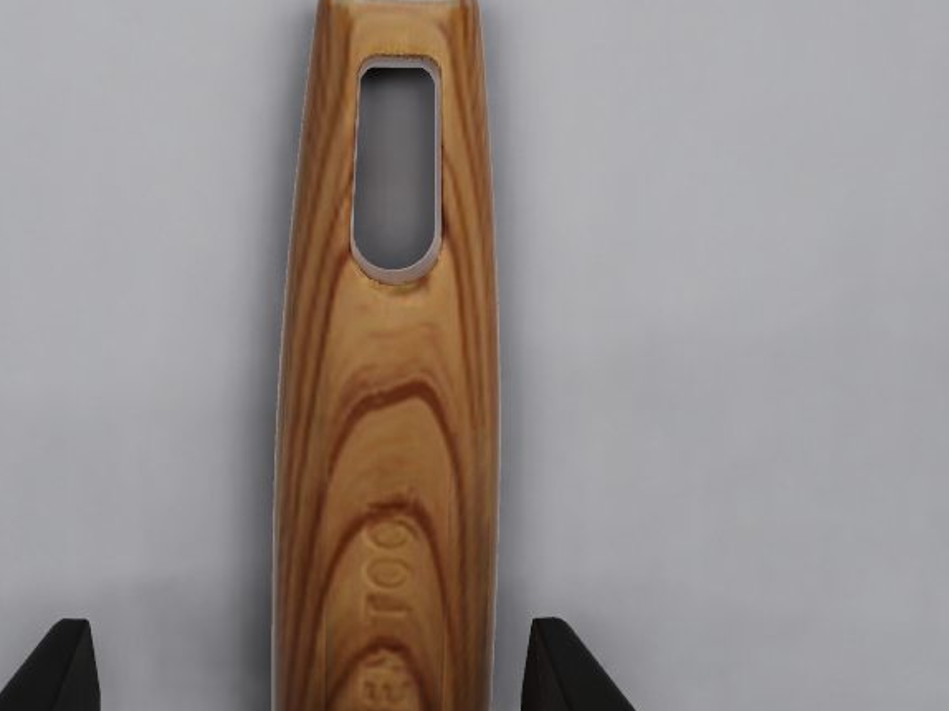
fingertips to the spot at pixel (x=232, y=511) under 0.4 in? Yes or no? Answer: no
